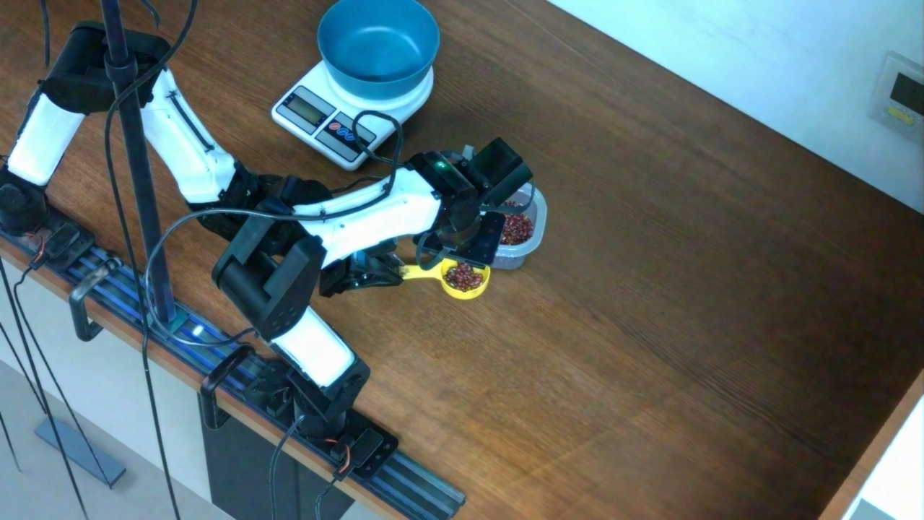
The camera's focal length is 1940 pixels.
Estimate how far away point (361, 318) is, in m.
2.527
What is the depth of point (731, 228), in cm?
263.5
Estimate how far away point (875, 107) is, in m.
2.556
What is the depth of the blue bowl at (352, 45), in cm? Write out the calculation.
True size ≈ 16.1 cm
Opposite edges: (320, 50), (437, 50)
Size in pixels = 437 - 320 = 117 px
Depth = focal length × true size / size in pixels = 1940 × 16.1 / 117 = 267.0 cm
